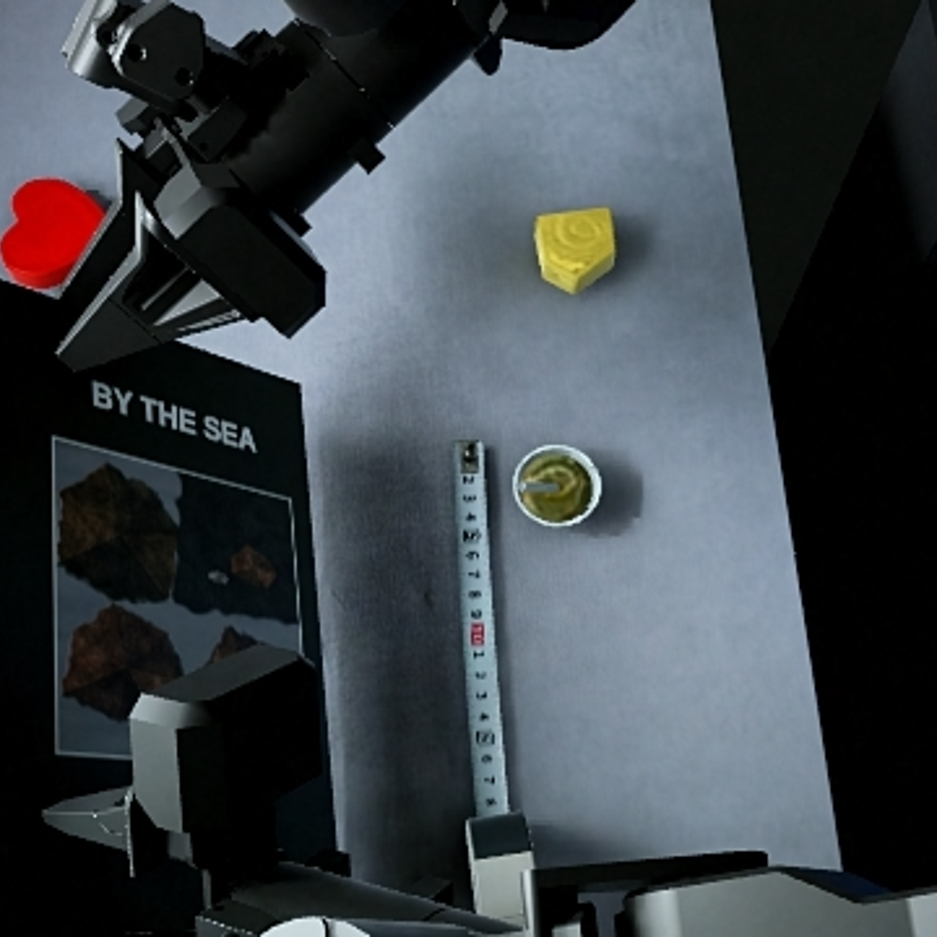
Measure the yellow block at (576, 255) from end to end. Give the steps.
True size ≈ 4.4 cm
Opposite edges: (571, 211), (581, 288)
Size in pixels = √((581 - 571)² + (288 - 211)²) = 78 px
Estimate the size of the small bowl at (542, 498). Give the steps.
True size ≈ 4.1 cm
Opposite edges: (556, 445), (556, 525)
Size in pixels = 525 - 445 = 80 px
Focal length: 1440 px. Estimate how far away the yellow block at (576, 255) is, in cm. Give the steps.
Distance = focal length · true size / size in pixels = 1440 · 4.4 / 78 = 81.2 cm
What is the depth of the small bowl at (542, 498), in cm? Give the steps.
Distance = focal length · true size / size in pixels = 1440 · 4.1 / 80 = 73.8 cm
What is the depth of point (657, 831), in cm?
67.2
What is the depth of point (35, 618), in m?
0.521
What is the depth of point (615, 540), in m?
0.725
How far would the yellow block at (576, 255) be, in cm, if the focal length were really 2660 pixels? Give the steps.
Distance = focal length · true size / size in pixels = 2660 · 4.4 / 78 = 150.1 cm
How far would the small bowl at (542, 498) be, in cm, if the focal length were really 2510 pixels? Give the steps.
Distance = focal length · true size / size in pixels = 2510 · 4.1 / 80 = 128.6 cm
